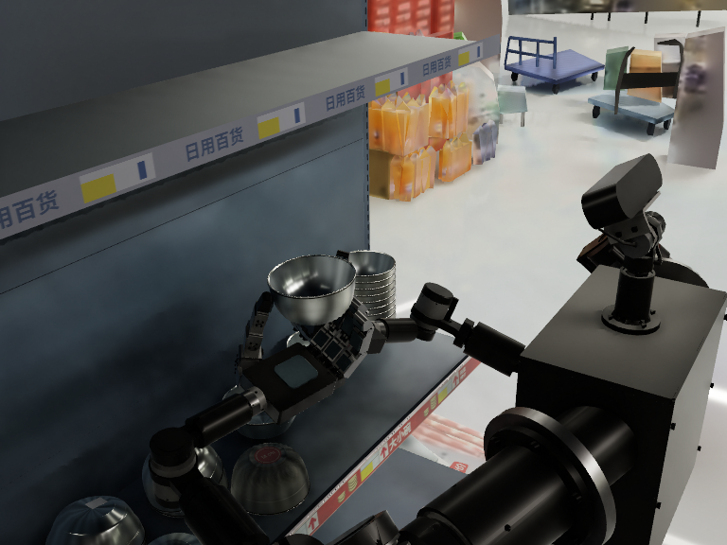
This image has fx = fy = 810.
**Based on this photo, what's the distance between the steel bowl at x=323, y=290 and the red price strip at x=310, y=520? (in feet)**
~1.3 ft

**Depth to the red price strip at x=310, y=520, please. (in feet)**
~4.5 ft

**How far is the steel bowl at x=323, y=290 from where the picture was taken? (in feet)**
~4.4 ft

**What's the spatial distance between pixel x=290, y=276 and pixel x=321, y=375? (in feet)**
~0.6 ft

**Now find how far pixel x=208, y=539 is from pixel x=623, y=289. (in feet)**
~2.0 ft

